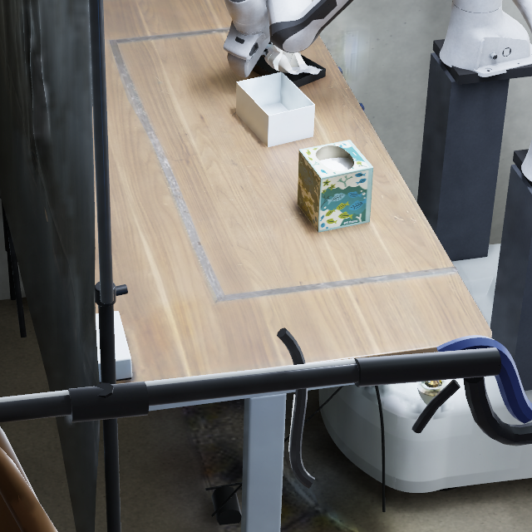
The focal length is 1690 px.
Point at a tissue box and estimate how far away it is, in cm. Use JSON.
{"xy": [343, 186], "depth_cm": 328.0}
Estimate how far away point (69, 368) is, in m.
3.19
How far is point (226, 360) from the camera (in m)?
2.99
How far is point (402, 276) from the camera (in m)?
3.20
